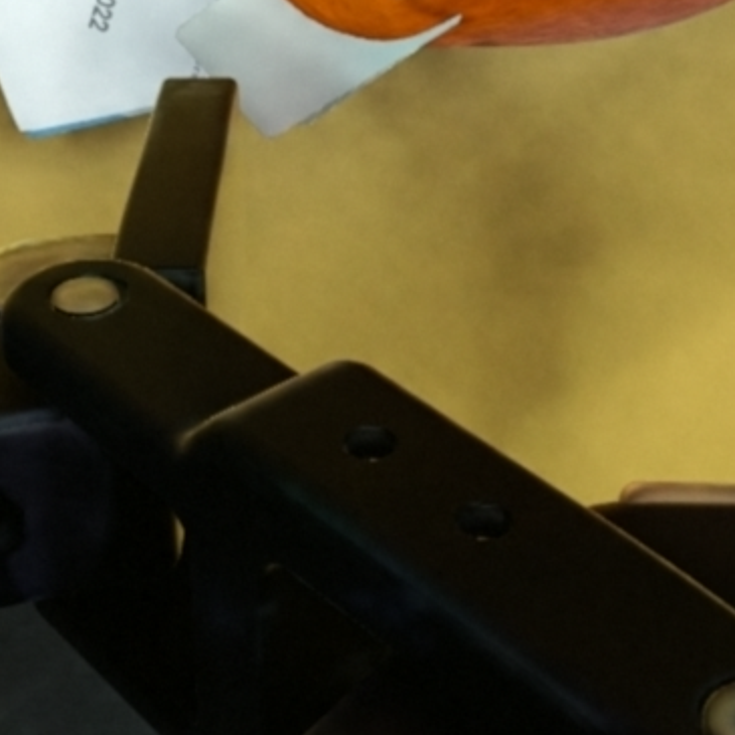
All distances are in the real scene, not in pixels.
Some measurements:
Estimate the distance that separates the spot at pixel (204,725) and the spot at pixel (292,286). -> 13.0 cm
the spot at pixel (1,113) vs the spot at pixel (129,220), which is further away -> the spot at pixel (1,113)
What distance is the spot at pixel (292,286) from the camera at? -> 23.5 cm
Work out which of the spot at pixel (611,433) and the spot at pixel (172,355) is closer to the camera. -> the spot at pixel (172,355)
Report the depth value at the spot at pixel (204,725). -> 11.0 cm
How far is the spot at pixel (699,208) from where the picture was taken? -> 23.6 cm
Give me the direct distance from the spot at pixel (611,433) to the spot at pixel (699,208). -> 3.6 cm
